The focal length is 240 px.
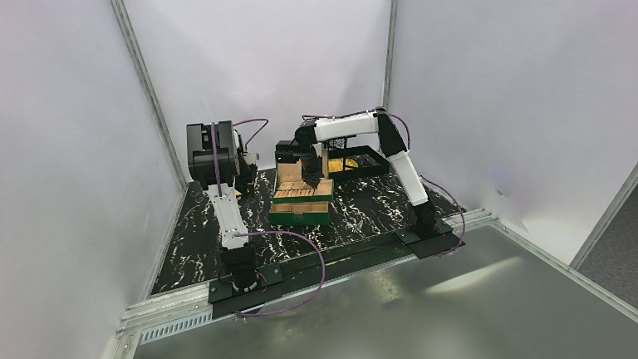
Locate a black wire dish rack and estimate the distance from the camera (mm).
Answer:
[344, 174], 1141 mm

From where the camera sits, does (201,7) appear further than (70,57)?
Yes

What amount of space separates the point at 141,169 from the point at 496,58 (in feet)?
4.304

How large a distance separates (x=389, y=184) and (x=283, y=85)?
740mm

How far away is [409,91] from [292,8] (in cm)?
69.6

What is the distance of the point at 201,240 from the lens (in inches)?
33.81

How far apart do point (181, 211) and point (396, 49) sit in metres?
1.332

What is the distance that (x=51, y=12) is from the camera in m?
0.571

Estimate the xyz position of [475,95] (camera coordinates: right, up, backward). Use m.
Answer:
(0.590, 0.314, -0.890)

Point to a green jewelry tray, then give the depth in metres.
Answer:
(292,188), 0.931 metres

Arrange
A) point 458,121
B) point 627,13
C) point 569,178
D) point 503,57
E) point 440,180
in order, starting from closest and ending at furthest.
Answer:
point 627,13
point 569,178
point 503,57
point 458,121
point 440,180

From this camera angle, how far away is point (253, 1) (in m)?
1.034

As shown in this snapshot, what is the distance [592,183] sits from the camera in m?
0.625

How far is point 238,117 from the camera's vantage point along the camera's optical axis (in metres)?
1.228

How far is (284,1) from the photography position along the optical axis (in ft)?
3.505

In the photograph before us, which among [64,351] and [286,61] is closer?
[64,351]

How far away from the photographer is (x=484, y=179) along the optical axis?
0.918 metres

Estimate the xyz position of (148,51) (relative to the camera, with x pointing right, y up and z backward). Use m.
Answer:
(-0.721, 0.542, -0.998)

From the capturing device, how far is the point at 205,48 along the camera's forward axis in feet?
3.462
